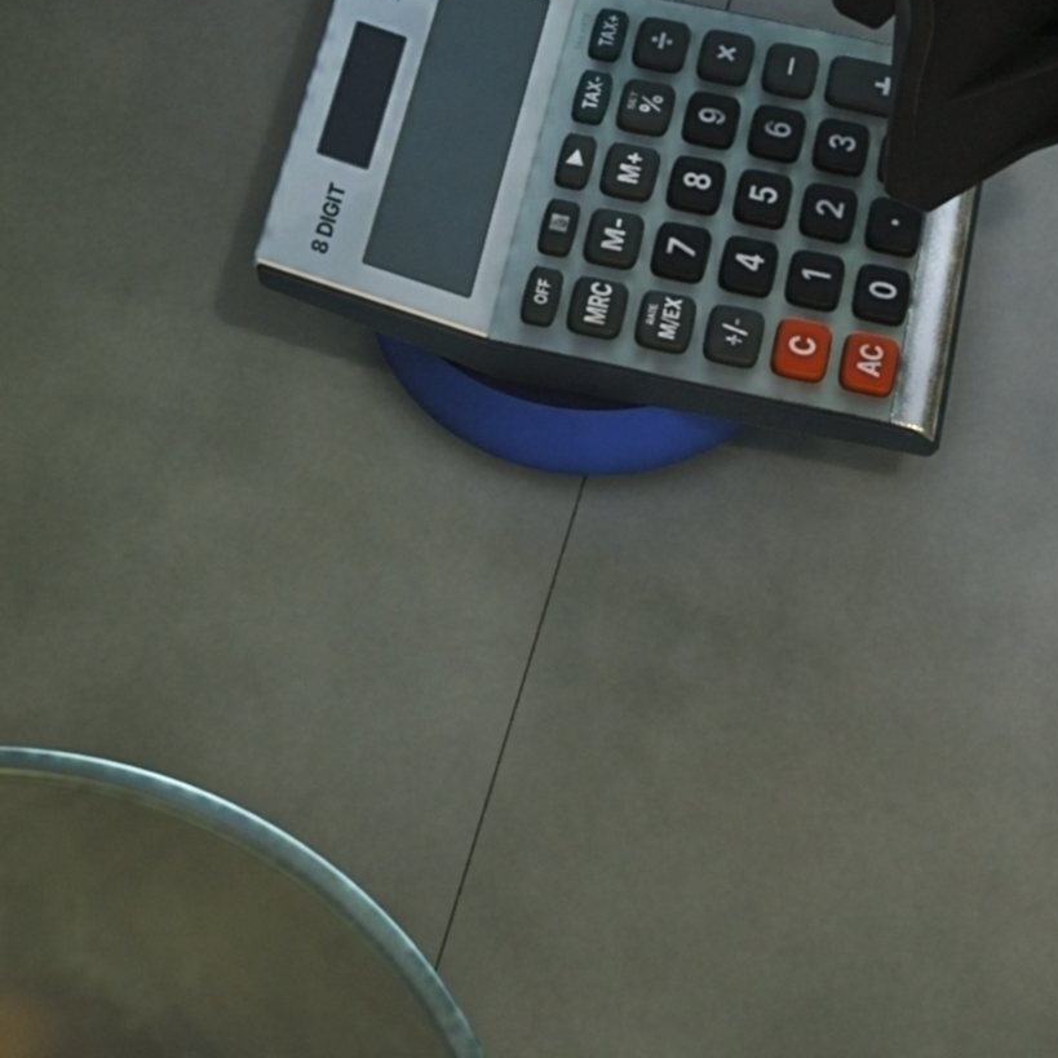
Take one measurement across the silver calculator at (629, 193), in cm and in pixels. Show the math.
Physical size ≈ 14.2 cm
Edge pixels: (299, 109), (966, 280)
Size in the image = √((966 - 299)² + (280 - 109)²) = 689 px
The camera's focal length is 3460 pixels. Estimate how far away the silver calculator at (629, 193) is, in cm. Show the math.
Depth = focal length · physical size / size in the image = 3460 · 14.2 / 689 = 71.3 cm
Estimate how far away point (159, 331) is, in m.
0.745
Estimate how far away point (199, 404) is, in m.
0.735
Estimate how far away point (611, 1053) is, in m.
0.654
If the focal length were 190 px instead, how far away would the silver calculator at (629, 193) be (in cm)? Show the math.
Depth = focal length · physical size / size in the image = 190 · 14.2 / 689 = 3.9 cm
